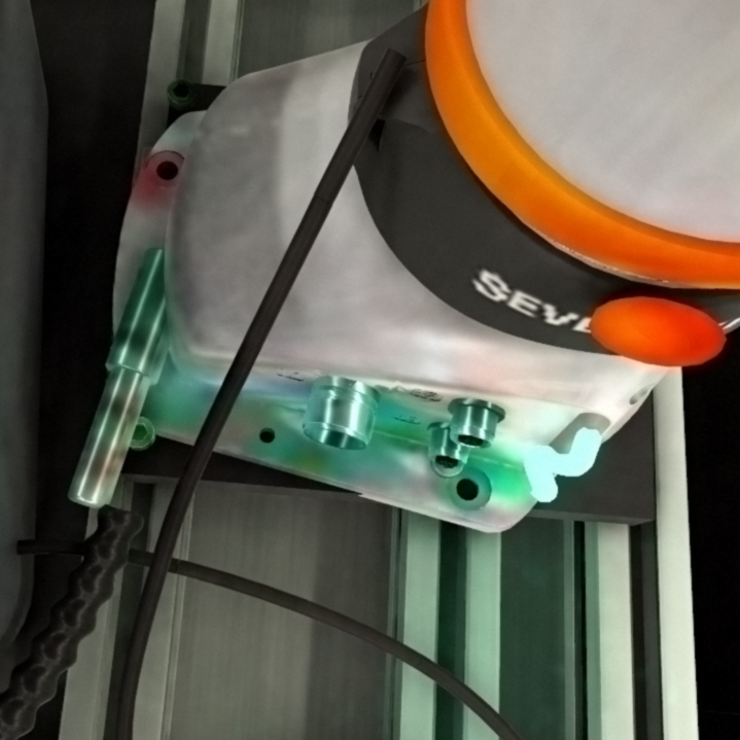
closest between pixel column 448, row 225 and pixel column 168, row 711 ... pixel column 448, row 225
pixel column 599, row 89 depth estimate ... 158mm
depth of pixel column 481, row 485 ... 320mm
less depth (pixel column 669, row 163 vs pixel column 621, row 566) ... pixel column 669, row 163
